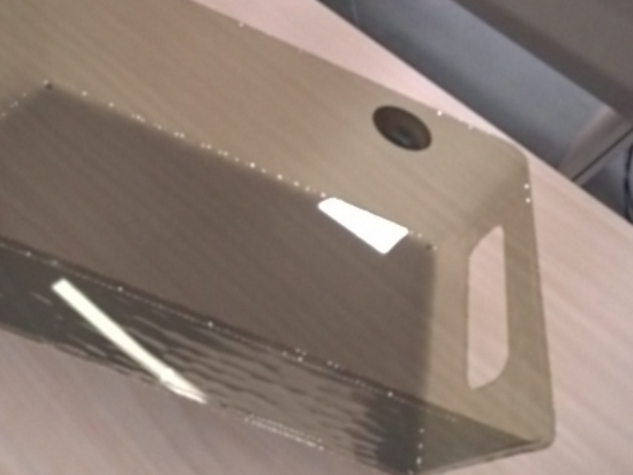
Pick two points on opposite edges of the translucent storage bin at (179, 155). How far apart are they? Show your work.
Actual size ≈ 16.9 cm
Edges: (102, 368), (234, 18)
Size in pixels = √((234 - 102)² + (368 - 18)²) = 374 px
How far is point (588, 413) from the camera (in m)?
0.24
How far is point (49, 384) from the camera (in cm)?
17.6
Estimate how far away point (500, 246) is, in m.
0.30
